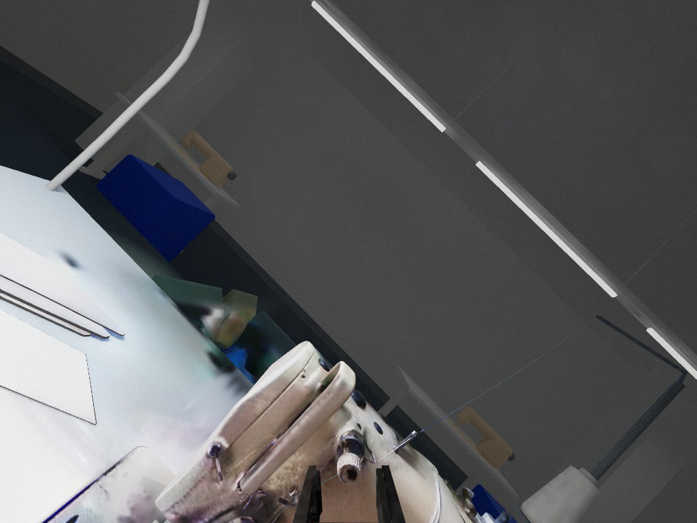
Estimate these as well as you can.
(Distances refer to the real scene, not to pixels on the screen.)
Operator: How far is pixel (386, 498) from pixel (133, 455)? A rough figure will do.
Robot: 12 in.
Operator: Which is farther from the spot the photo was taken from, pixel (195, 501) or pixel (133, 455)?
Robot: Pixel (133, 455).
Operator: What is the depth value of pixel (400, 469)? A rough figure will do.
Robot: 8 in.
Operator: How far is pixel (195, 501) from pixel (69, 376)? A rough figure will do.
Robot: 9 in.
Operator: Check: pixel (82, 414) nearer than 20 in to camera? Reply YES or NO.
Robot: YES.
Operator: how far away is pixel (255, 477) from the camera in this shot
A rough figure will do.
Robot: 7 in.
